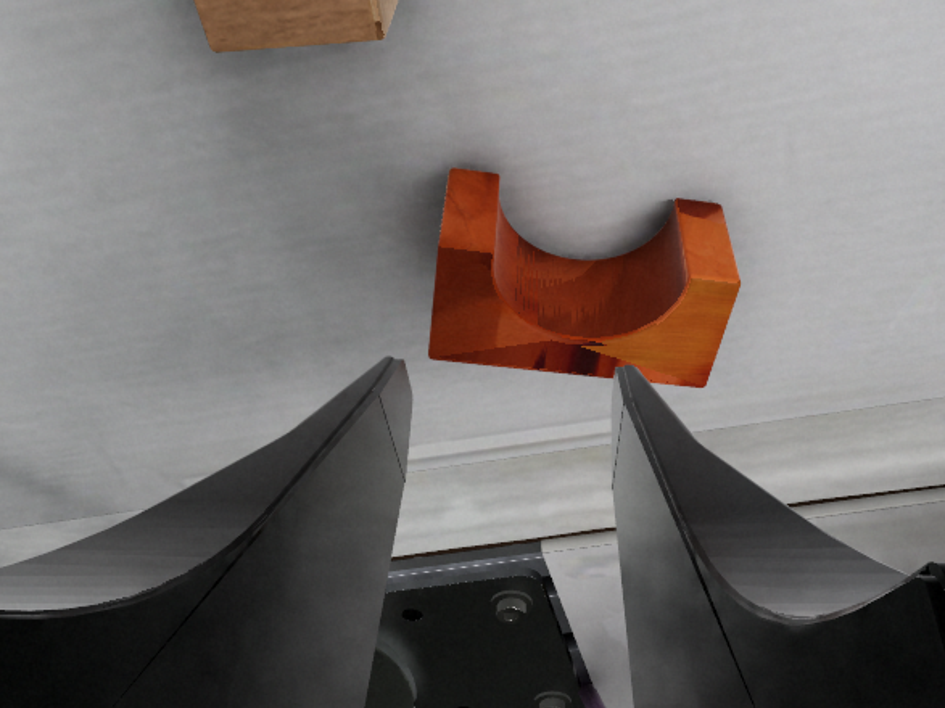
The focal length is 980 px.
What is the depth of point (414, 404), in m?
0.252
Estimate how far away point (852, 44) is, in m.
0.191
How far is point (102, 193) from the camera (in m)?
0.210
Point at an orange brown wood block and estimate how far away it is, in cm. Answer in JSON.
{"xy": [490, 319], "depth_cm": 19.5}
